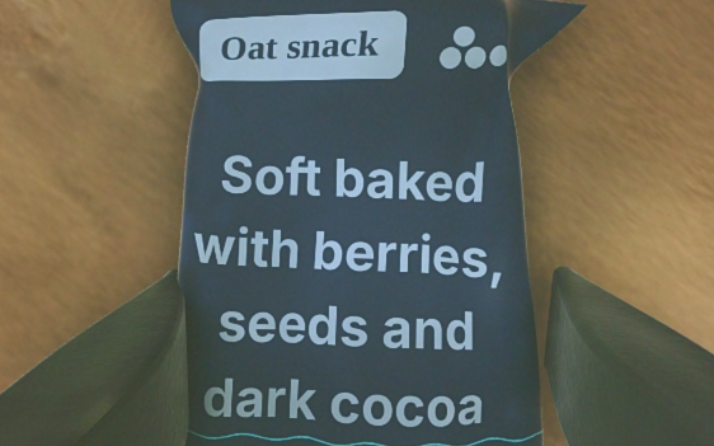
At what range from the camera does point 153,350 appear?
3.77 inches

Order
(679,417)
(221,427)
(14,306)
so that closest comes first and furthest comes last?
(679,417) → (221,427) → (14,306)

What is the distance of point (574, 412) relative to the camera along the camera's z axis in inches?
4.22

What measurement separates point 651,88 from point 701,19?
0.64 inches

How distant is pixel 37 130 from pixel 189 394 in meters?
0.064

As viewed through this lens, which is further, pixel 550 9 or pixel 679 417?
pixel 550 9

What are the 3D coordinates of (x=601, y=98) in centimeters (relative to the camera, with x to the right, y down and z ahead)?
(4.5, -2.3, 14.7)

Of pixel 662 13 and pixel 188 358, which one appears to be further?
pixel 662 13

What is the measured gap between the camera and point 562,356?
0.375 feet

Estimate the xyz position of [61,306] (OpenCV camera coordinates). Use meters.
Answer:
(-0.054, 0.015, 0.143)

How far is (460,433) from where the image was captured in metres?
0.114

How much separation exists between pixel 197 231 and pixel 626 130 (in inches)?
3.20

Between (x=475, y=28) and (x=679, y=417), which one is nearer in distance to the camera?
(x=679, y=417)

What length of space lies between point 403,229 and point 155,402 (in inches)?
1.68

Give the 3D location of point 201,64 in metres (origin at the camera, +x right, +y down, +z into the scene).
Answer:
(-0.024, -0.024, 0.123)

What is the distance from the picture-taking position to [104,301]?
0.143 m

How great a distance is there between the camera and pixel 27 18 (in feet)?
0.487

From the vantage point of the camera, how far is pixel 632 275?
0.144 metres

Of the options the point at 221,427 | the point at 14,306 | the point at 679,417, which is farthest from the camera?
the point at 14,306

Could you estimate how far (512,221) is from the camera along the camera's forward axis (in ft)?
0.371

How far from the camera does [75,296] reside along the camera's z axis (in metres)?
0.143

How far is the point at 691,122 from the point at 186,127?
0.304ft
